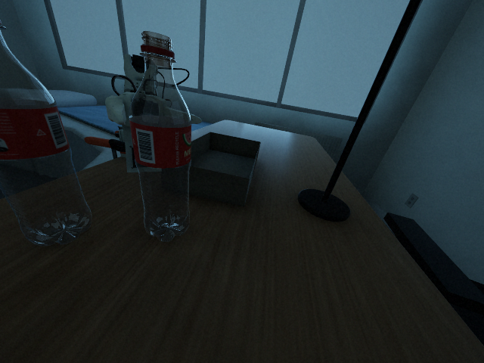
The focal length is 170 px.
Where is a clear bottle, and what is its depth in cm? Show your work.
Position in the image: (162, 141)
Endpoints: (147, 31), (176, 235)
Size in the image = √((176 − 147)² + (235 − 31)²) = 206 px
Physical size ≈ 22.7 cm
Depth = focal length × physical size / size in the image = 170 × 22.7 / 206 = 18.7 cm
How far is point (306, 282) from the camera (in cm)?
23.3
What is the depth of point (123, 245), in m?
0.24
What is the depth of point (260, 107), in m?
2.00
